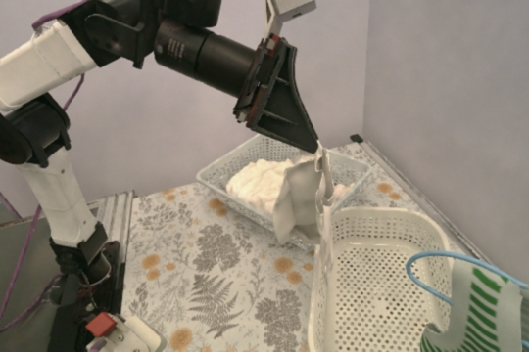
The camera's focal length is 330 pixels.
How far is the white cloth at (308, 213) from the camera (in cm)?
44.7
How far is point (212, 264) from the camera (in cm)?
72.7
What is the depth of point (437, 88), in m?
0.707
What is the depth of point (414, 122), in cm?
81.7
